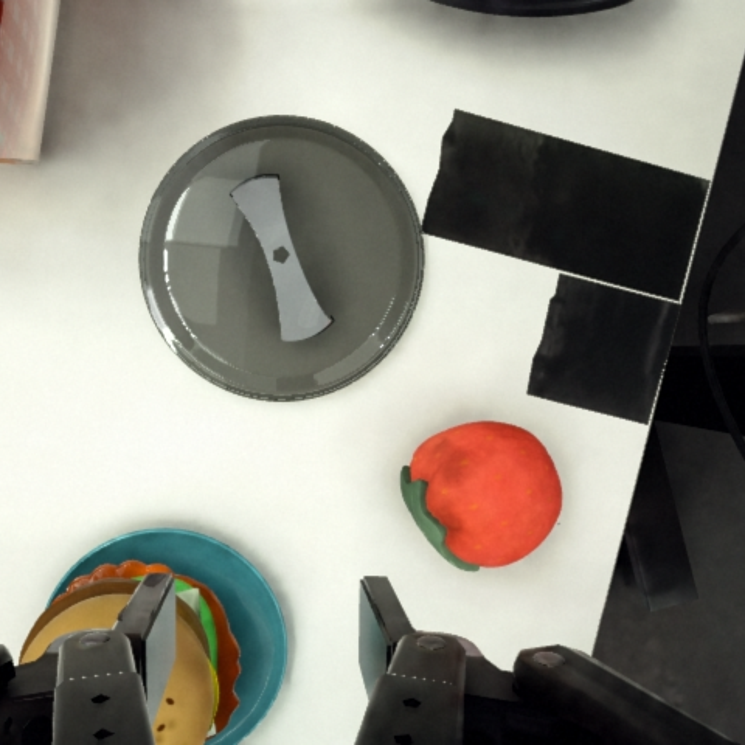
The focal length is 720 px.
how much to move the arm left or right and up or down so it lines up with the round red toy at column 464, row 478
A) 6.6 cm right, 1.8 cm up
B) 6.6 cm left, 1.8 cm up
A)

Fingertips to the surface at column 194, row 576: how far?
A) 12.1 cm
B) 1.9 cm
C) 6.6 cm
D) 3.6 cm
A)

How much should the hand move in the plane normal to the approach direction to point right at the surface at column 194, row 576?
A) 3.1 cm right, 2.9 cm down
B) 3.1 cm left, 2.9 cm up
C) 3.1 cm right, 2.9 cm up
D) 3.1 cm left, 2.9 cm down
D)

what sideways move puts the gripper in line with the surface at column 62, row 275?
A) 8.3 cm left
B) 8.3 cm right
A)

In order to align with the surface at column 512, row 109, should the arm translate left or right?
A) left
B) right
B)

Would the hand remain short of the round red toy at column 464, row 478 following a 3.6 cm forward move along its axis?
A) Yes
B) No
A)

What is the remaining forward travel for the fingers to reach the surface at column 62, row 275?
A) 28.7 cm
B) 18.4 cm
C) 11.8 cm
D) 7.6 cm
C)

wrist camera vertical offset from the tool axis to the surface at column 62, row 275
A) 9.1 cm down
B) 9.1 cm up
B)

